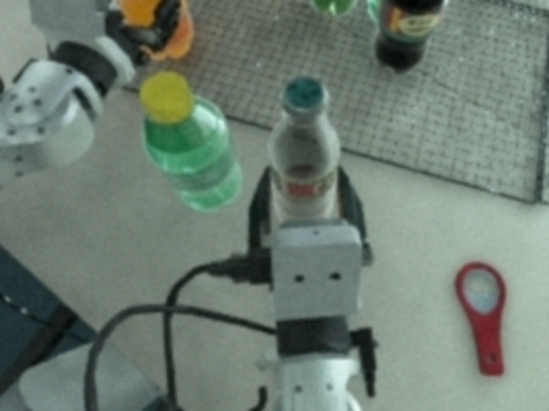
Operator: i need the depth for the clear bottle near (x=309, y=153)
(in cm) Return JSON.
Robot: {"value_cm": 28.2}
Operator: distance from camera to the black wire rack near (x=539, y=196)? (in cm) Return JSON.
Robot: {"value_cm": 40.7}
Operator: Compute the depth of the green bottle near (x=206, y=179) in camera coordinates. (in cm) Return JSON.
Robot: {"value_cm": 35.4}
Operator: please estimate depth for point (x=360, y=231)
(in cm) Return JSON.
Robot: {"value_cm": 31.7}
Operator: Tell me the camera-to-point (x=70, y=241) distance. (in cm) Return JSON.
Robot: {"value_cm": 43.8}
